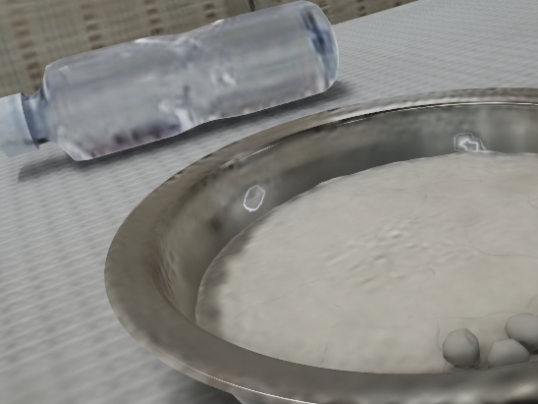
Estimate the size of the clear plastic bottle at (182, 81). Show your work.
Real size ≈ 16.5 cm
Endpoints: (25, 121), (336, 43)
Size in the image = √((336 − 25)² + (121 − 43)²) = 321 px
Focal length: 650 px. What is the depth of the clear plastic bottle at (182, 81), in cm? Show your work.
Distance = focal length × real size ÷ size in the image = 650 × 16.5 ÷ 321 = 33.4 cm
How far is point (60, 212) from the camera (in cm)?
28.1
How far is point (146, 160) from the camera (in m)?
0.32
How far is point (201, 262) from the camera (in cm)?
16.6
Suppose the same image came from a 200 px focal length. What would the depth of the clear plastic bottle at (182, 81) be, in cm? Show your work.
Distance = focal length × real size ÷ size in the image = 200 × 16.5 ÷ 321 = 10.3 cm
